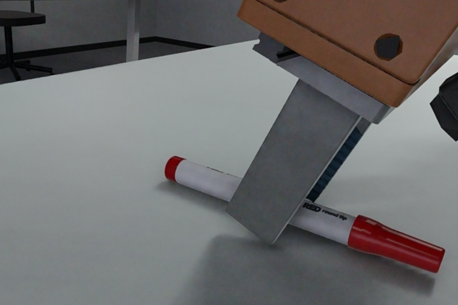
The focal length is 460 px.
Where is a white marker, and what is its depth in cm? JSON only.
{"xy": [211, 182], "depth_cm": 22.0}
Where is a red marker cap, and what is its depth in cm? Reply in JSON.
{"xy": [367, 241], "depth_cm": 18.0}
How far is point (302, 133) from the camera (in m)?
0.161
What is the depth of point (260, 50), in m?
0.112
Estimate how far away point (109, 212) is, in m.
0.205
